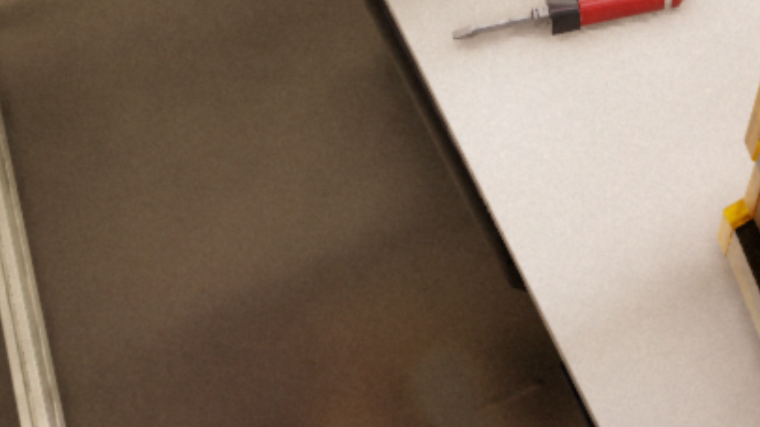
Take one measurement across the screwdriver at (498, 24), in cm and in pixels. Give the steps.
Real size: about 8.0 cm
Opposite edges: (453, 35), (579, 7)
Size in pixels = sqrt((579 - 453)^2 + (35 - 7)^2) = 129 px
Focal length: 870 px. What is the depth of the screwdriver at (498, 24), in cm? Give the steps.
Depth = focal length * real size / size in pixels = 870 * 8.0 / 129 = 54.0 cm
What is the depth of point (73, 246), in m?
1.30
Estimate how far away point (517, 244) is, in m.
0.49
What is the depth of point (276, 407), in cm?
113.5
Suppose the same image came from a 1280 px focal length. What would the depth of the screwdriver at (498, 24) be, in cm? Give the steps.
Depth = focal length * real size / size in pixels = 1280 * 8.0 / 129 = 79.4 cm
